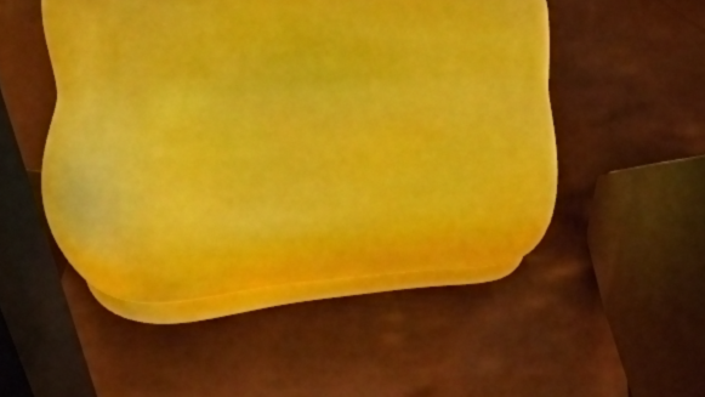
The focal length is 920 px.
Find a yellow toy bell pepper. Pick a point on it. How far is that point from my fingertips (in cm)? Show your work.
Where the fingertips would meet: pixel (330, 203), depth ≈ 12.8 cm
Yellow toy bell pepper: pixel (176, 101), depth ≈ 9.3 cm
Forward = object depth - fingertip depth = 9.3 - 12.8 = -3.5 cm
Right of the fingertips ≈ -1.3 cm
Down from the fingertips ≈ -1.2 cm
Total distance = sqrt(forward^2 + right^2 + down^2) = sqrt((-3.5)^2 + (-1.3)^2 + (-1.2)^2) = 3.9 cm
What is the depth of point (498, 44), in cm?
9.9
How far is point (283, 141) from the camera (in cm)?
9.4
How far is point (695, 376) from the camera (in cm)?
9.0
